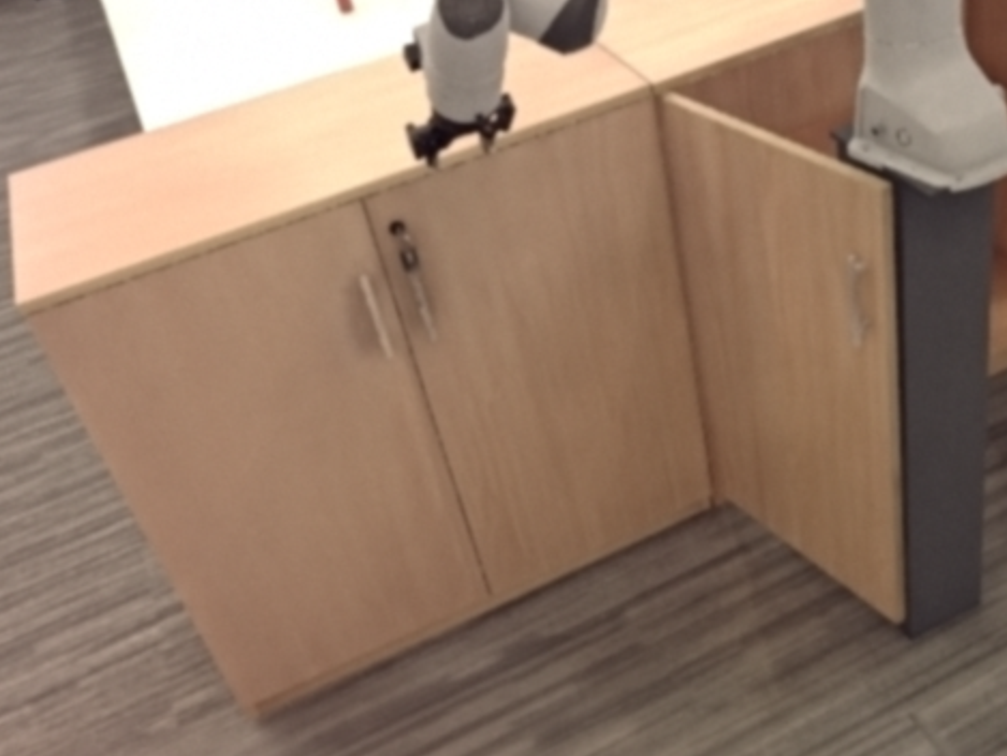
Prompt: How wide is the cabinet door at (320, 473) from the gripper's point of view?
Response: about 0.44 m

